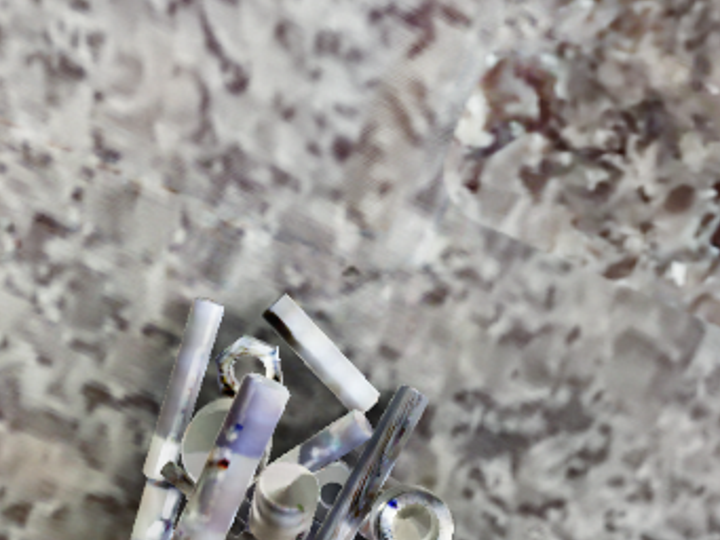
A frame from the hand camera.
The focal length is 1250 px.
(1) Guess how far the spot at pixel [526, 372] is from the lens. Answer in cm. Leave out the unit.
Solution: 26.8
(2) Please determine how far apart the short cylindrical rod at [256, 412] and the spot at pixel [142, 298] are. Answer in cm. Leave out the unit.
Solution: 3.9
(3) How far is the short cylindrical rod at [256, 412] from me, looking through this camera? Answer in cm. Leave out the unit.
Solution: 24.6
